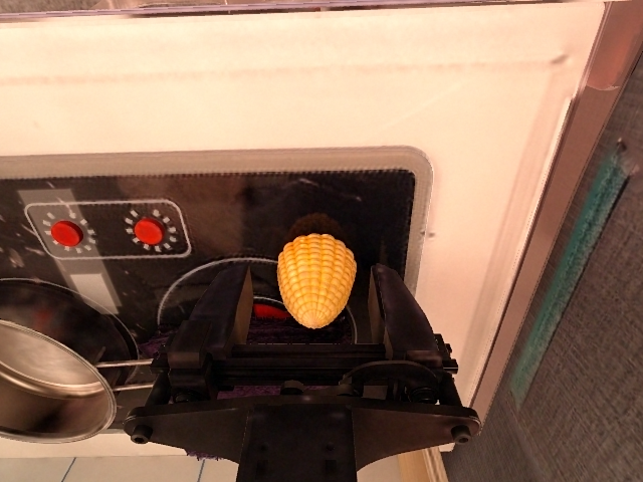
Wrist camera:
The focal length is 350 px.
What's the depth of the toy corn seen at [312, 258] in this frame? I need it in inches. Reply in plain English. It's 5.7 inches away.
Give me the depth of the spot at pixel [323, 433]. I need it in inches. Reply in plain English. The spot at pixel [323, 433] sits about 3.5 inches away.
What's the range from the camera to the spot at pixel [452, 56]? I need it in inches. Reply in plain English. Somewhere near 4.9 inches.
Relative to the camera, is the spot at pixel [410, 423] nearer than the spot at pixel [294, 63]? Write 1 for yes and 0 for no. 1
